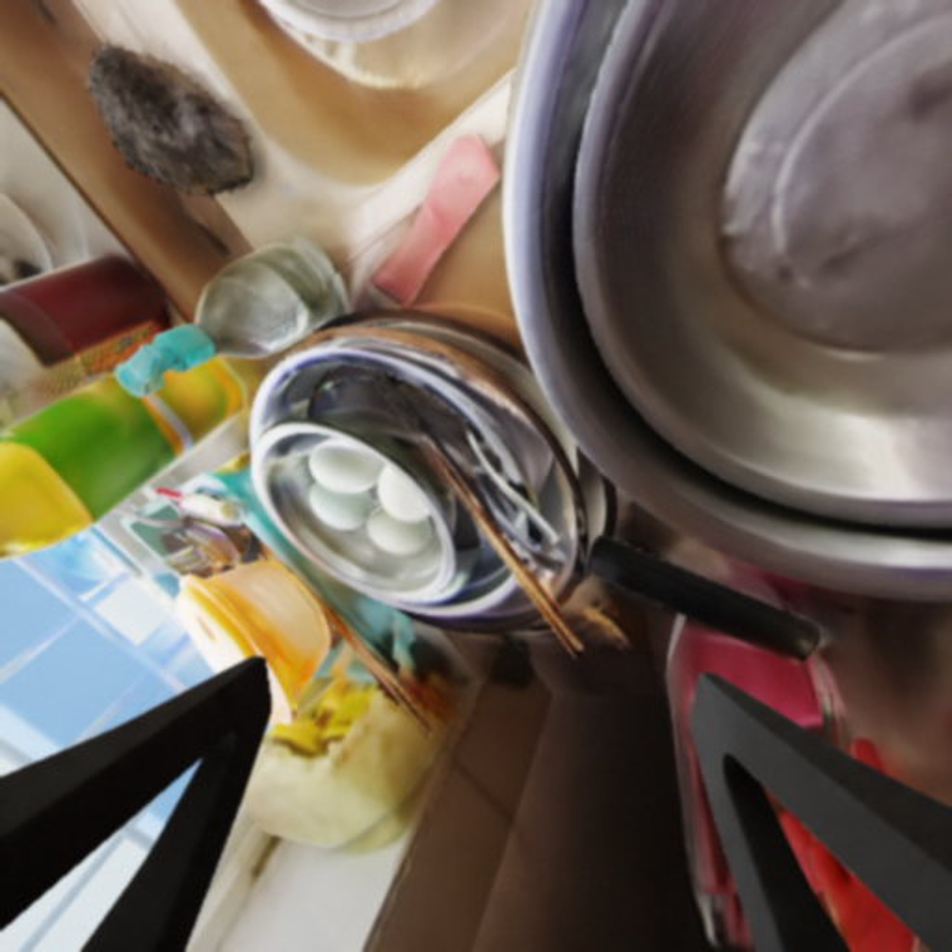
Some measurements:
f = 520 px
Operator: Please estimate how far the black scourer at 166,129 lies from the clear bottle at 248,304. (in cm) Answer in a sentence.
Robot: The direct distance between the black scourer at 166,129 and the clear bottle at 248,304 works out to 12.8 cm.
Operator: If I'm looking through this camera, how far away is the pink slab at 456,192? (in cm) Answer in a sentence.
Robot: The z-distance from the camera to the pink slab at 456,192 is 33.7 cm.
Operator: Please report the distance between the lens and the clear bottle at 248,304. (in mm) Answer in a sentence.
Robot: From the viewpoint of this photo, the clear bottle at 248,304 is 370 mm away.
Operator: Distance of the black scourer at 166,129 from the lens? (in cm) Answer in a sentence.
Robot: From where the picture was taken, the black scourer at 166,129 is about 35.7 cm away.
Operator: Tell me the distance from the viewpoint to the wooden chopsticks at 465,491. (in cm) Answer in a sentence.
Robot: The distance from the camera to the wooden chopsticks at 465,491 is 35.1 cm.
